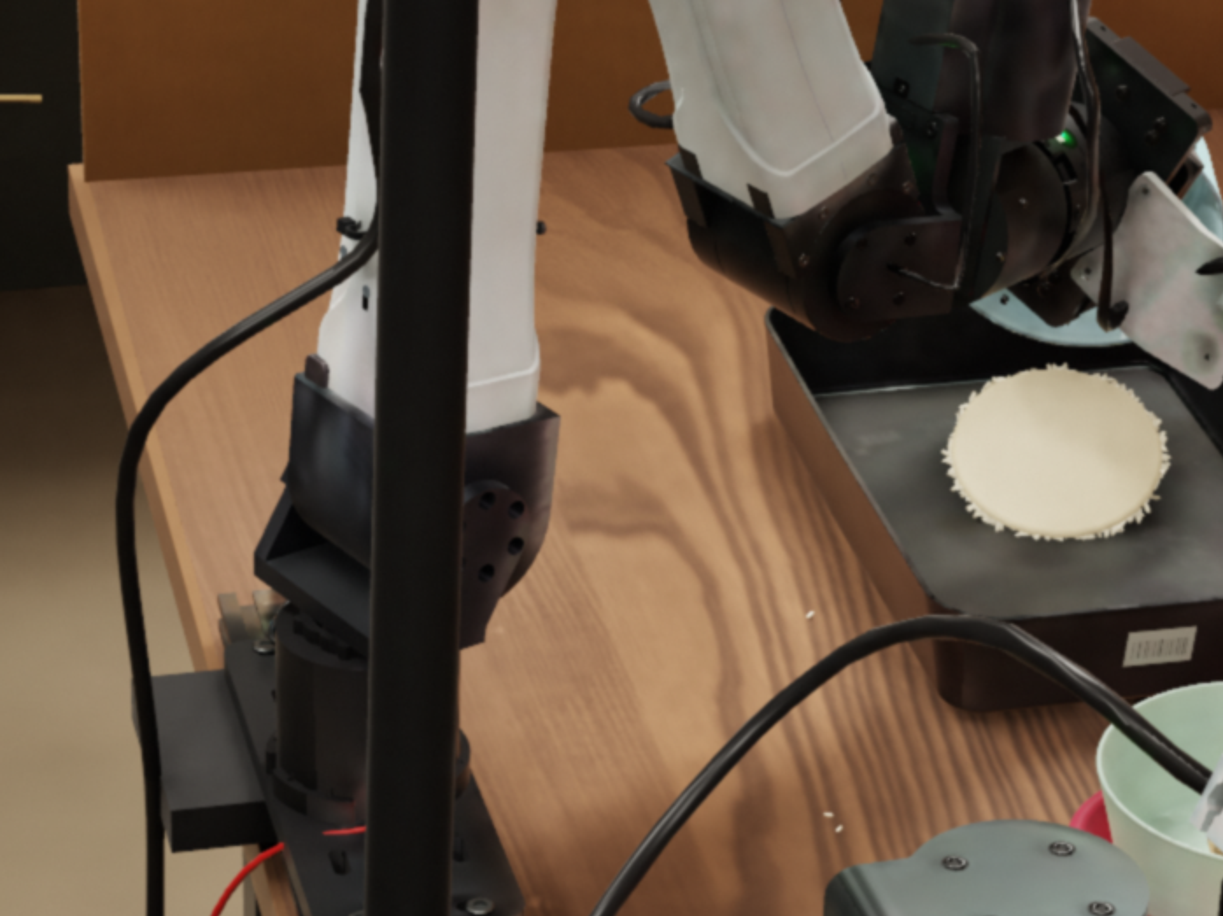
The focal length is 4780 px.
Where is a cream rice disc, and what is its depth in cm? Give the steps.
Position in the image: (1003, 443)
Endpoints: (947, 464), (1164, 442)
Apparent size = √((1164 - 947)² + (464 - 442)²) = 218 px
True size ≈ 8.8 cm
Distance = focal length × true size / apparent size = 4780 × 8.8 / 218 = 193.0 cm
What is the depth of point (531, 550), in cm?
159.6
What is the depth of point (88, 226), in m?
2.096
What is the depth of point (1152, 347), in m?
1.772
